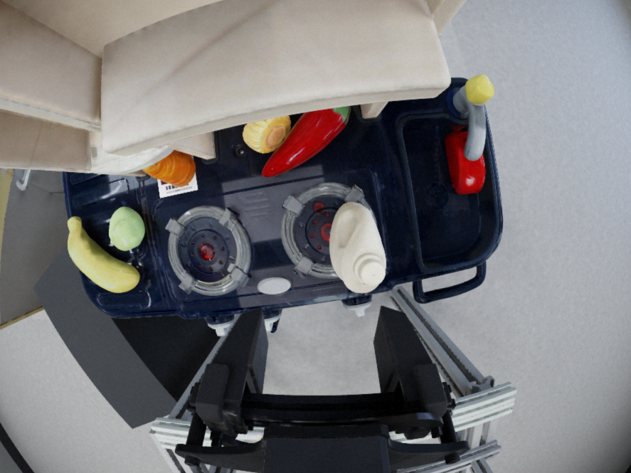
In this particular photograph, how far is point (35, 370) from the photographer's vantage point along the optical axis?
89.2 cm

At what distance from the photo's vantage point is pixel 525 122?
29.07 inches

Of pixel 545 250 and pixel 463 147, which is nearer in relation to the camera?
pixel 463 147

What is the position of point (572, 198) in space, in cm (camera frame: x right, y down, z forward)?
(90.3, -12.0, 76.9)

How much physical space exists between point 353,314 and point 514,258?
0.54 metres

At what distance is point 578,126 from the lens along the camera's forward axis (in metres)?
0.73

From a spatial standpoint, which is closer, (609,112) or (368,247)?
(368,247)

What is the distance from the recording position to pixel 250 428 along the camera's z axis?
99 millimetres

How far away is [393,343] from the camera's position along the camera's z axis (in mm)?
108

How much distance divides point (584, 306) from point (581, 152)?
59.8 centimetres

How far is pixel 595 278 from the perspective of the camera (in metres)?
0.81

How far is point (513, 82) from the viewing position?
72.1 cm

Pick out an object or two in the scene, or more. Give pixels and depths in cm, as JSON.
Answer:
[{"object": "grey faucet", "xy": [481, 92], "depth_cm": 18.2}, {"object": "red chili pepper", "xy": [317, 133], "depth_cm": 21.4}, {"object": "yellow banana", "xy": [122, 277], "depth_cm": 23.2}, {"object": "light green pear", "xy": [126, 225], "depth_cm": 22.0}, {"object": "white bottle", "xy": [356, 257], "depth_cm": 16.2}]

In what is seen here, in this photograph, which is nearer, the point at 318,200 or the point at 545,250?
the point at 318,200

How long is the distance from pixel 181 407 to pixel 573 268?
1.24 metres

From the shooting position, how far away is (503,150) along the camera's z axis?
753 mm

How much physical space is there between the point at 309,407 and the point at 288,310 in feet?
2.44

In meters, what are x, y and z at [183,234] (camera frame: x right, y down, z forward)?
(-0.119, -0.001, 0.251)
